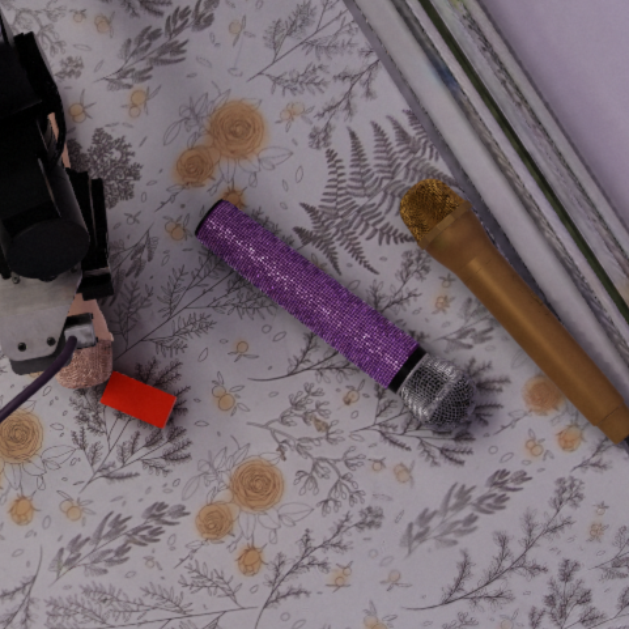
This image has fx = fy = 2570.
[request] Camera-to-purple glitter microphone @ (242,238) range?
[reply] About 6.2 feet.
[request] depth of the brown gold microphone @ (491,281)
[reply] About 6.1 feet.
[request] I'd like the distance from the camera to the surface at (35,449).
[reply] About 6.3 feet.
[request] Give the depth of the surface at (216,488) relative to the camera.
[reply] About 6.2 feet.
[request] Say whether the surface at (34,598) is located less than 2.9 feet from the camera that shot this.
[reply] No.
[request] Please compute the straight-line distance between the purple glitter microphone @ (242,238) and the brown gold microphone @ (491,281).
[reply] About 0.6 feet.
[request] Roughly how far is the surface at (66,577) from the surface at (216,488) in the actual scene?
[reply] About 0.4 feet.
